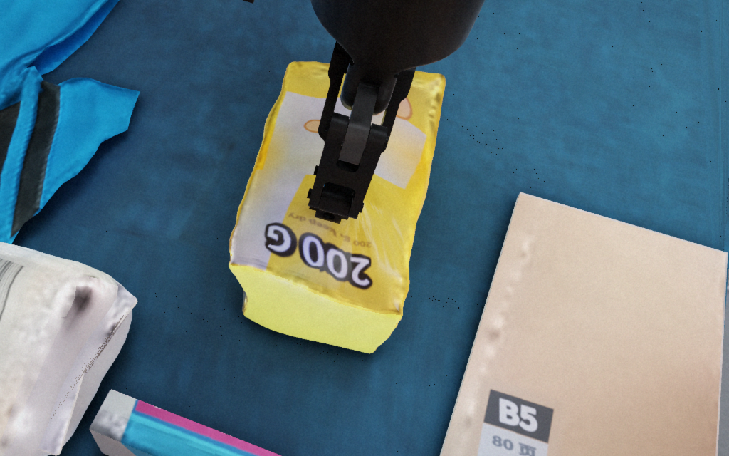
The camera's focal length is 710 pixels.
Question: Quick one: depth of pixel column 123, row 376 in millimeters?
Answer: 408mm.

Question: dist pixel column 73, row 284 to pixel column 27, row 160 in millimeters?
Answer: 149mm.

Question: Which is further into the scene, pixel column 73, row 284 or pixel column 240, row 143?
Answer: Pixel column 240, row 143.

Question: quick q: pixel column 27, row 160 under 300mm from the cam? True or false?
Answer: False.

